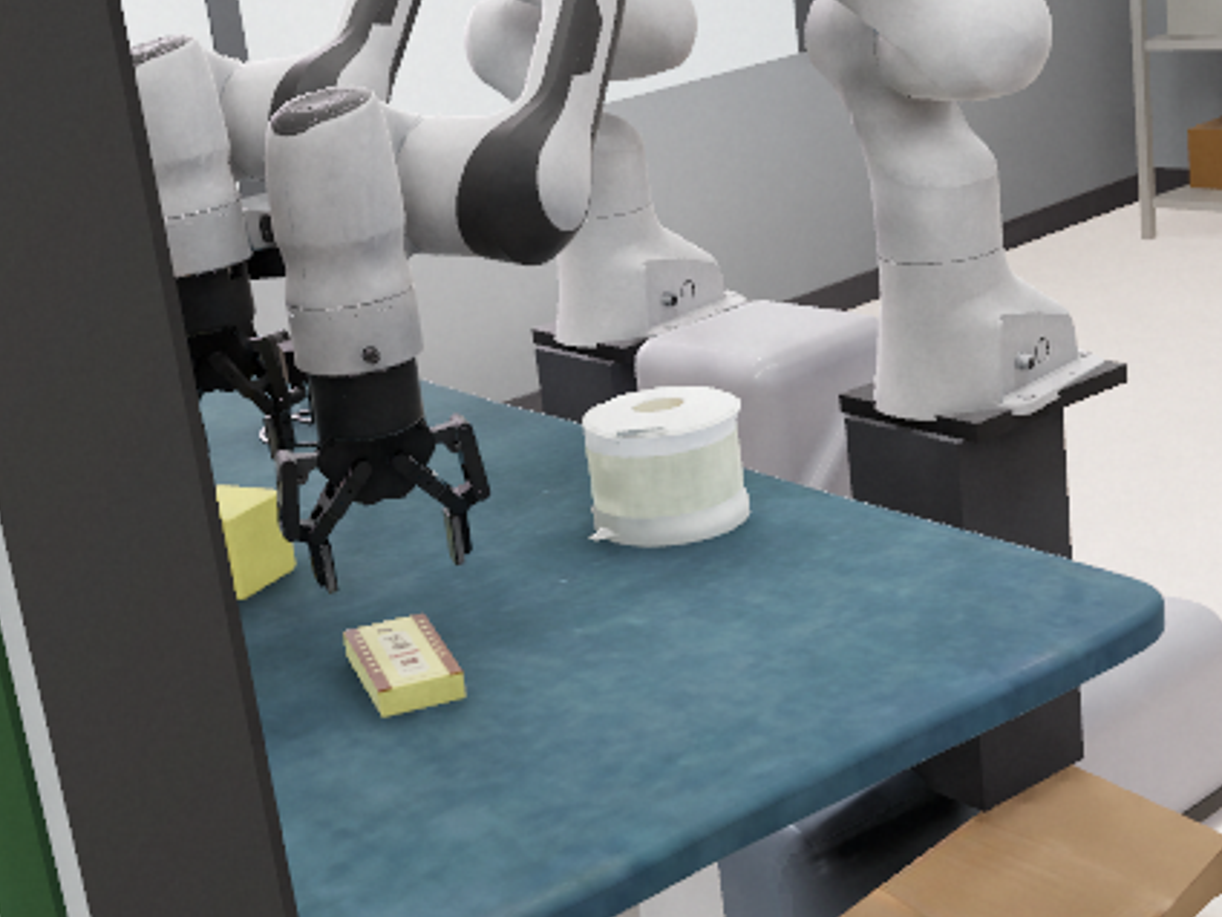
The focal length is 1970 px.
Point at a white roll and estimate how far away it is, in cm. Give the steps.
Position in the image: (678, 445)
Endpoints: (590, 470), (740, 463)
Size in the image = sqrt((740 - 590)^2 + (470 - 463)^2) = 150 px
Physical size ≈ 12.2 cm
Depth = focal length * physical size / size in the image = 1970 * 12.2 / 150 = 160.2 cm
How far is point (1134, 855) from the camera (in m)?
1.777
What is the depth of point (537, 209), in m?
1.279
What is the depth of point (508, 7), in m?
2.105
